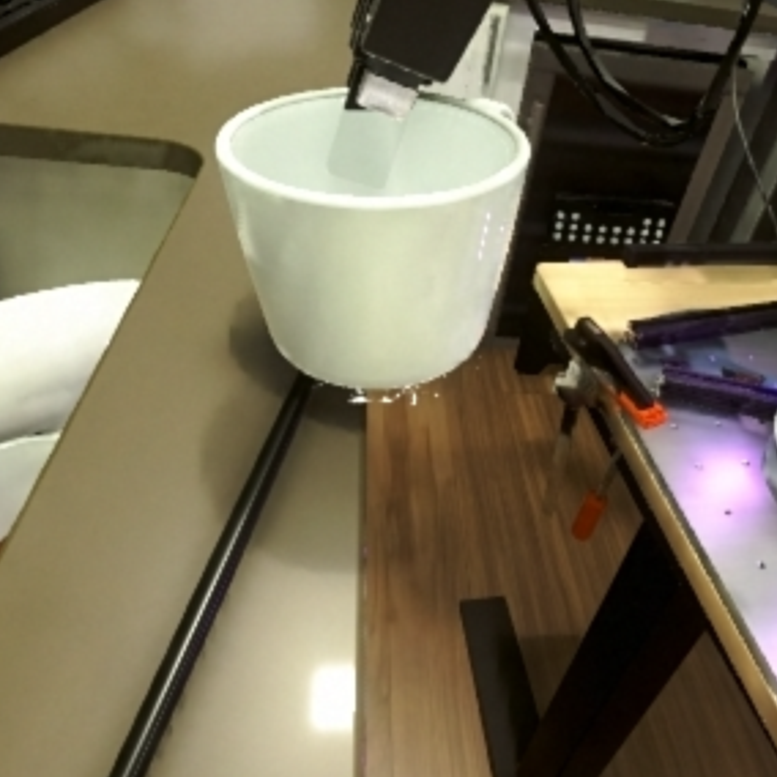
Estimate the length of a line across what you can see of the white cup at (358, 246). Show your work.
Real size ≈ 7.5 cm
Opposite edges: (241, 246), (508, 246)
Size in pixels = 508 - 241 = 267 px
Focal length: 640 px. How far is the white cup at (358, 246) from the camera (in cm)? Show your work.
Depth = focal length · real size / size in pixels = 640 · 7.5 / 267 = 18.0 cm
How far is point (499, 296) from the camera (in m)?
1.61
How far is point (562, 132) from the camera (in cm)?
141.9
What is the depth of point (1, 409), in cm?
31.9
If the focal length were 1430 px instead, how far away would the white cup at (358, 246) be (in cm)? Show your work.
Depth = focal length · real size / size in pixels = 1430 · 7.5 / 267 = 40.2 cm
